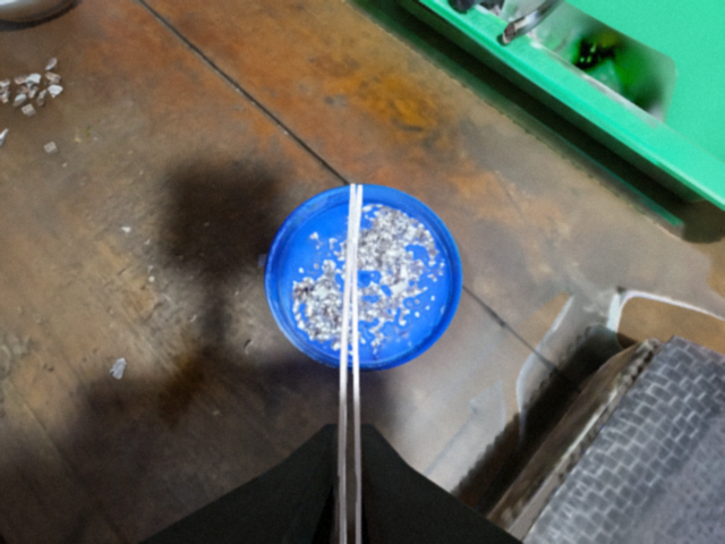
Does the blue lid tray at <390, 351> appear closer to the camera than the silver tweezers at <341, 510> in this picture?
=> no
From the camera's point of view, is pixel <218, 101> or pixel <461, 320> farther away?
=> pixel <218, 101>
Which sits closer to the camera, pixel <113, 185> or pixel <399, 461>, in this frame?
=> pixel <399, 461>
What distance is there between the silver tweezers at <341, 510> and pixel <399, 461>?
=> 1.3 inches
